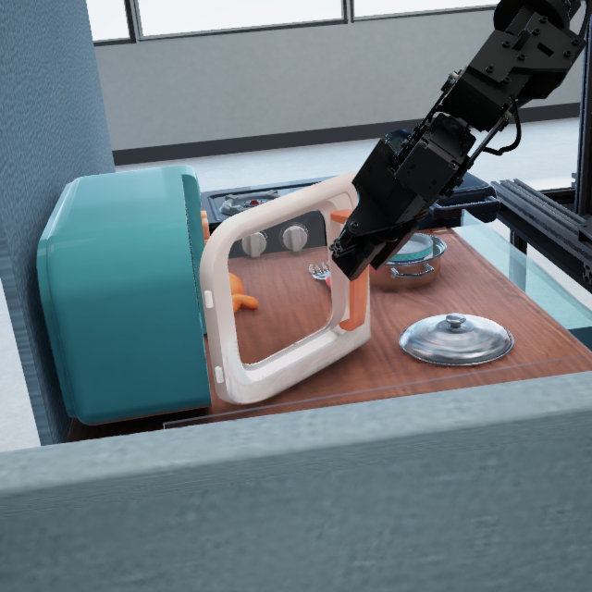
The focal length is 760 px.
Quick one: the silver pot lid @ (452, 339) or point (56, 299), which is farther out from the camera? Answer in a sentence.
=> Checking point (56, 299) against the silver pot lid @ (452, 339), the farther from the camera turns out to be the silver pot lid @ (452, 339).
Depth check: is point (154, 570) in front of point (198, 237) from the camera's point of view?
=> Yes.
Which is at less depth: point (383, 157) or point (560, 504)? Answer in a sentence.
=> Point (383, 157) and point (560, 504) differ in depth, and the closer of them is point (560, 504).
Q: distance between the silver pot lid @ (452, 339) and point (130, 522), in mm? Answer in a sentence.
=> The distance from the silver pot lid @ (452, 339) to point (130, 522) is 328 millimeters.
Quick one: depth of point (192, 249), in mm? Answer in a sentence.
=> Relative to the camera, point (192, 249) sits at a depth of 662 millimeters.
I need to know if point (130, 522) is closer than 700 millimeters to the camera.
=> Yes.
